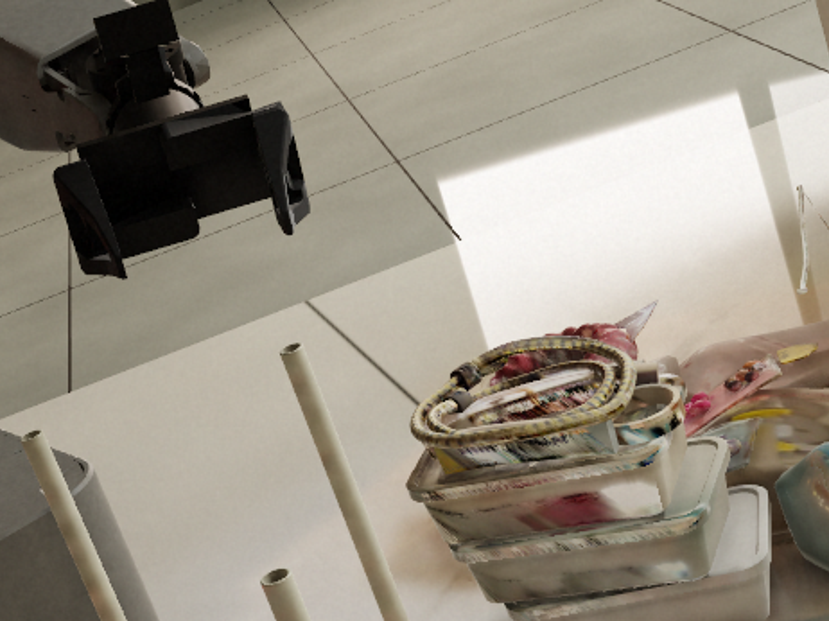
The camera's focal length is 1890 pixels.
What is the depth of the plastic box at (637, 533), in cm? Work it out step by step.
True span ≈ 17.8 cm
Opposite edges: (486, 600), (728, 493)
Span in pixels = √((728 - 486)² + (600 - 493)²) = 265 px
Distance from the camera = focal length × true span / span in pixels = 1890 × 17.8 / 265 = 127.0 cm
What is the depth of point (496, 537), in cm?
127.6
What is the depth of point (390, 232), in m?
2.381
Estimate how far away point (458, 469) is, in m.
1.266
